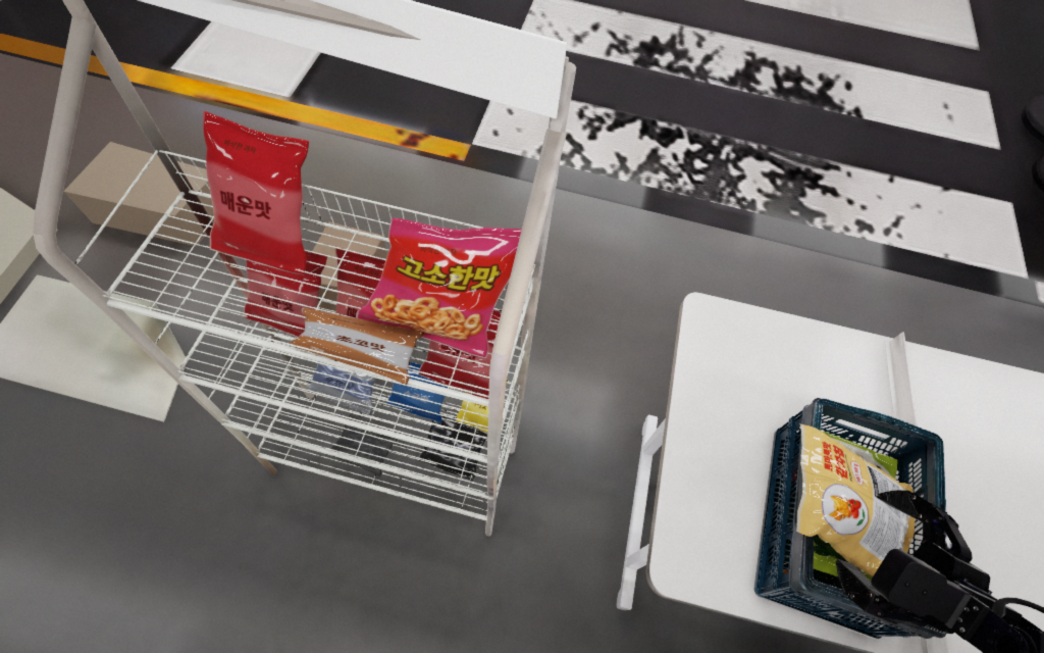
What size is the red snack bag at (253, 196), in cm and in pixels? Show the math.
Actual size ≈ 22.0 cm
Opposite edges: (253, 262), (255, 130)
Size in pixels = sqrt((255 - 253)^2 + (262 - 130)^2) = 132 px
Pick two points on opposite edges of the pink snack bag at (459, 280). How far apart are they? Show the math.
Actual size ≈ 18.1 cm
Opposite edges: (386, 259), (501, 293)
Size in pixels = sqrt((501 - 386)^2 + (293 - 259)^2) = 120 px
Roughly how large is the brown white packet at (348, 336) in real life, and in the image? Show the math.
Actual size ≈ 18.0 cm
Opposite edges: (304, 325), (411, 352)
Size in pixels = sqrt((411 - 304)^2 + (352 - 325)^2) = 110 px
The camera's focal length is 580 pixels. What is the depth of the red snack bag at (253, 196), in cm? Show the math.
Depth = focal length * actual size / size in pixels = 580 * 22.0 / 132 = 96.7 cm
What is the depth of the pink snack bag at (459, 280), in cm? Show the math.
Depth = focal length * actual size / size in pixels = 580 * 18.1 / 120 = 87.5 cm
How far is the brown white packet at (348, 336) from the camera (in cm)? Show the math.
Depth = focal length * actual size / size in pixels = 580 * 18.0 / 110 = 94.9 cm
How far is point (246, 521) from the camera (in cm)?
164.8
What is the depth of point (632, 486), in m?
1.768
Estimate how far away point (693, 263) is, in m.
2.193
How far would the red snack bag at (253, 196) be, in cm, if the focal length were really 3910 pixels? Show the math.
Depth = focal length * actual size / size in pixels = 3910 * 22.0 / 132 = 651.7 cm
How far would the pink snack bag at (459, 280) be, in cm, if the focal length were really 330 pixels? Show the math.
Depth = focal length * actual size / size in pixels = 330 * 18.1 / 120 = 49.8 cm
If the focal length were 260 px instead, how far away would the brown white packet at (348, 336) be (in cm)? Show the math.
Depth = focal length * actual size / size in pixels = 260 * 18.0 / 110 = 42.5 cm
